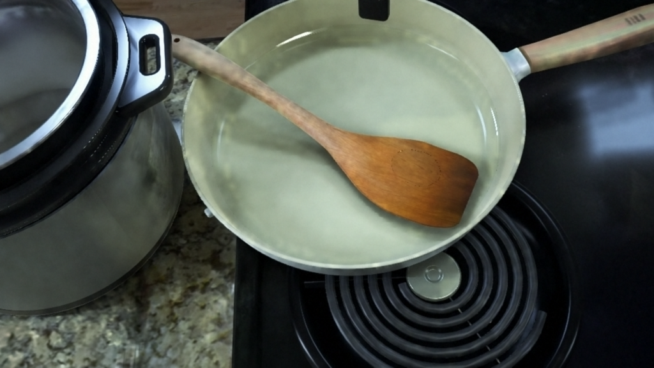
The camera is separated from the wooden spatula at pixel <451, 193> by 56 centimeters.
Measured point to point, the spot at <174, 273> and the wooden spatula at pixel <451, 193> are 27 centimeters apart.
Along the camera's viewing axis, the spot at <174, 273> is 63 centimeters out.
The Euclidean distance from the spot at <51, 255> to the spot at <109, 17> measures 19 centimeters.
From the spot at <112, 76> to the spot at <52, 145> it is 7 centimeters.
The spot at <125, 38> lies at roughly 51 centimeters from the camera.
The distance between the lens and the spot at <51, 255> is 52 centimeters.
